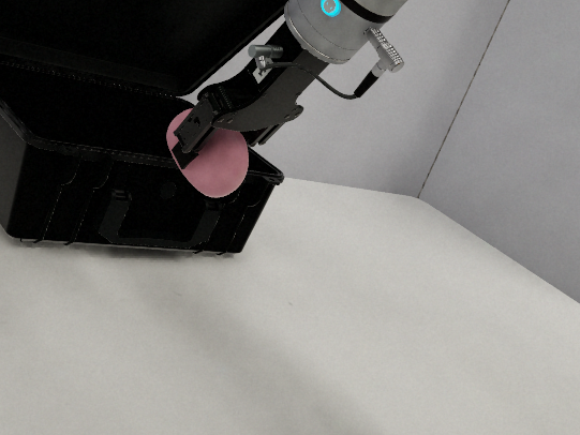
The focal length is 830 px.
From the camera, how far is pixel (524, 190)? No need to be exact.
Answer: 4 ft.
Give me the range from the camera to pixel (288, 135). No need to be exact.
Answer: 4 ft.
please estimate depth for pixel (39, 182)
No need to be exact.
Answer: 2 ft.
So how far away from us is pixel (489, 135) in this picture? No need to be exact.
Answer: 4 ft.
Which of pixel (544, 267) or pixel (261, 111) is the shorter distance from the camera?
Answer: Pixel (261, 111).
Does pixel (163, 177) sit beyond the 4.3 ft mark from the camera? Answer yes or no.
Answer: No.
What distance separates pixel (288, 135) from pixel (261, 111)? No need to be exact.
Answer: 2 ft.
